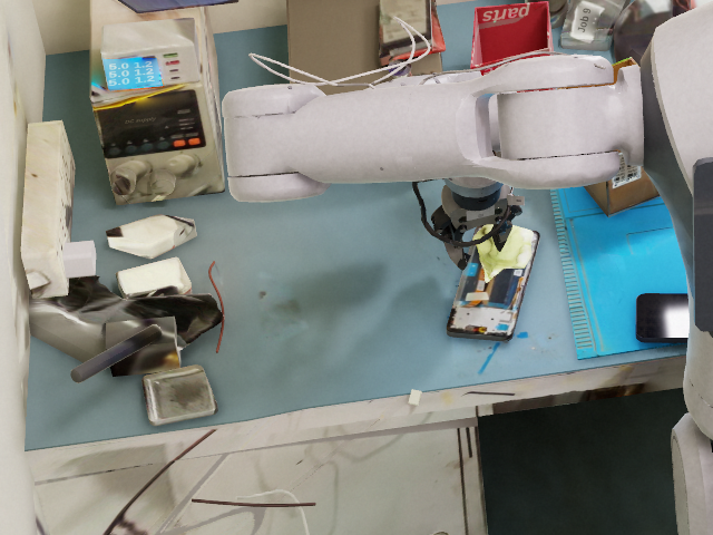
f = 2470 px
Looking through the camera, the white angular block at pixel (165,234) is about 2.97m away.
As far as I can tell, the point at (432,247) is 2.95m from the camera.
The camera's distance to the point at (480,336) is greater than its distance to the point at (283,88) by 0.44m.
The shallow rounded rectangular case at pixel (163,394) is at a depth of 2.83m.
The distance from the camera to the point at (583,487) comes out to 3.62m.
